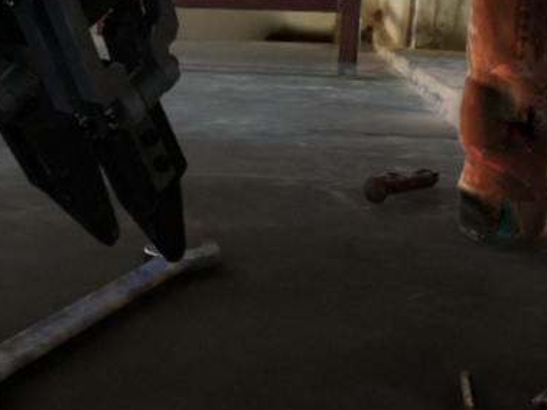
From the lens, the small splinter seen at [468, 378] is about 28.9 centimeters away.
A string stretched from the surface at [462, 205] to the surface at [68, 146] would measure 26.2 centimeters.
Out of the surface at [168, 240] and the rusty bolt seen at [381, 189], the one further from the camera is the rusty bolt seen at [381, 189].
In the depth comparison of the surface at [184, 2] and the surface at [162, 234], the closer one is the surface at [162, 234].
Along the camera's viewing axis, the surface at [110, 306] is 33.9 centimeters out.
Comparing the surface at [85, 93] and the surface at [462, 205], the more distant object is the surface at [462, 205].
